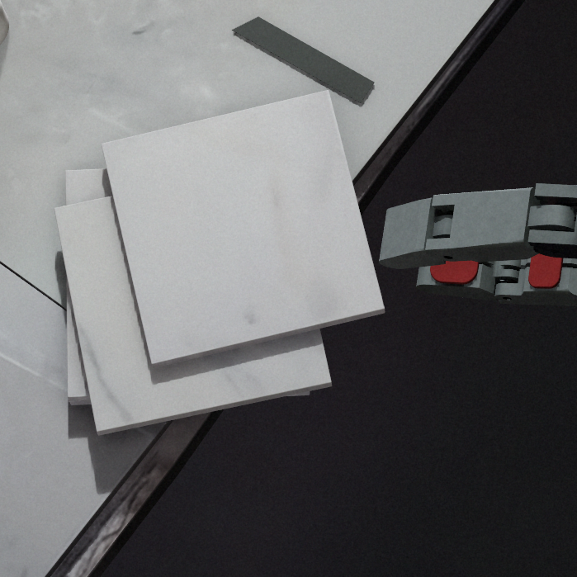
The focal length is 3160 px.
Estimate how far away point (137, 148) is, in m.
2.017
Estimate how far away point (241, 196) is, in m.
2.003
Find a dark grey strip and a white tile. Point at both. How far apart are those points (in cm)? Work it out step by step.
Dark grey strip: at (342, 84), depth ≈ 206.0 cm
White tile: at (246, 204), depth ≈ 200.1 cm
Difference in the image plane ≈ 10.1 cm
Depth difference = 206.0 − 200.1 = 5.9 cm
Distance = √(difference in the image plane² + depth difference²) = √(10.1² + 5.9²) = 11.7 cm
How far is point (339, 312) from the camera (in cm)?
197.4
